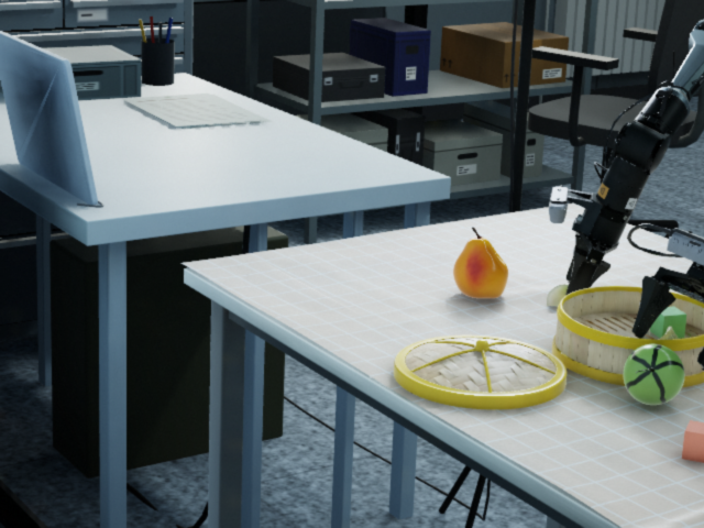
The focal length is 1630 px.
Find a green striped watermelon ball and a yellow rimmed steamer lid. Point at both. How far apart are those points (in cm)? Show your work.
Green striped watermelon ball: pixel (644, 381), depth ≈ 196.2 cm
Yellow rimmed steamer lid: pixel (459, 384), depth ≈ 197.9 cm
Offset across the image ≈ 22.2 cm
Depth offset = 197.9 − 196.2 = 1.7 cm
Distance = √(offset across the image² + depth offset²) = √(22.2² + 1.7²) = 22.3 cm
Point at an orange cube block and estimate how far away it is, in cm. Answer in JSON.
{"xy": [700, 437], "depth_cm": 183.5}
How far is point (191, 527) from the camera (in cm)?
321.5
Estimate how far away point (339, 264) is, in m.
2.486
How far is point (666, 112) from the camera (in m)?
2.270
